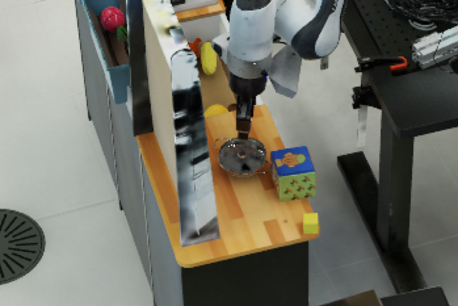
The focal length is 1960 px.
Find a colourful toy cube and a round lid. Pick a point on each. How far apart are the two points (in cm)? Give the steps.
Colourful toy cube: at (293, 162), depth ~ 397.5 cm
Round lid: at (236, 163), depth ~ 404.8 cm
Gap in the image plane ~ 11.1 cm
Depth gap = 404.8 - 397.5 = 7.3 cm
Total distance = sqrt(gap in the image plane**2 + depth gap**2) = sqrt(11.1**2 + 7.3**2) = 13.3 cm
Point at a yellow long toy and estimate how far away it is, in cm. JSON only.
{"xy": [209, 66], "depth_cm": 440.0}
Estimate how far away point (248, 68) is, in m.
3.835
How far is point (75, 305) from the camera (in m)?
4.611
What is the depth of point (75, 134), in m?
5.013
